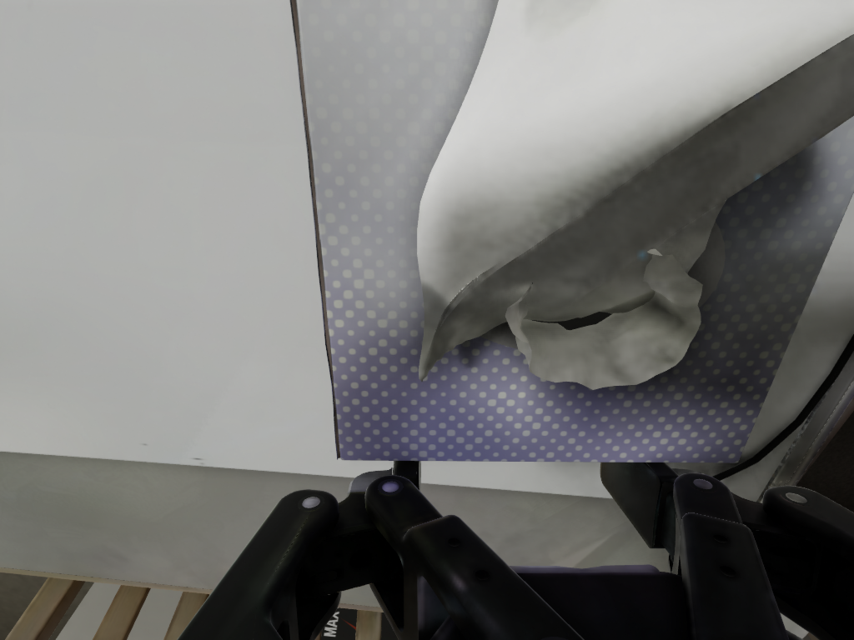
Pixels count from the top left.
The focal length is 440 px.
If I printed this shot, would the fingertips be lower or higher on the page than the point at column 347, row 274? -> lower
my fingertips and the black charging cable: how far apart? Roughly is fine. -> 9in
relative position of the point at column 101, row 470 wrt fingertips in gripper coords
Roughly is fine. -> left: 10in / down: 3in / forward: 5in
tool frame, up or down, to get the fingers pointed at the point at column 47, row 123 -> up
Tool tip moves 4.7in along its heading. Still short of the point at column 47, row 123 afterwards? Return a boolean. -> false
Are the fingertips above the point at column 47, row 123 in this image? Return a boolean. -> false
